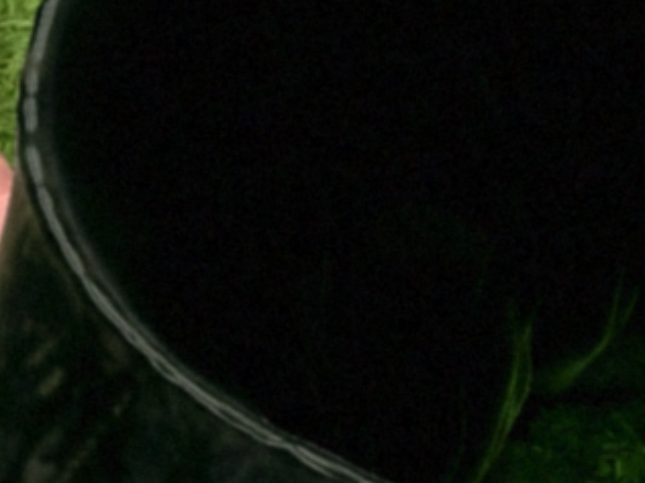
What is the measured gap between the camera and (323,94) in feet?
1.27

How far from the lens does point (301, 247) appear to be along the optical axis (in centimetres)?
37.8

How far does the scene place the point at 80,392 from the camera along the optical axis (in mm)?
271

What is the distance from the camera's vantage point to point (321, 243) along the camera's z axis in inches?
15.26

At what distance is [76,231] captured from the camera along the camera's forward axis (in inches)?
11.04

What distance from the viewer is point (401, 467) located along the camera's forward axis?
44.6 centimetres

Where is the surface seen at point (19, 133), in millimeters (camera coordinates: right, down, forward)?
(-46, -17, 288)

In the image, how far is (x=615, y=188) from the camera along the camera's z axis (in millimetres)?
471

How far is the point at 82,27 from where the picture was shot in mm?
310

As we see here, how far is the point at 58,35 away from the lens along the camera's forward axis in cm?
30.1
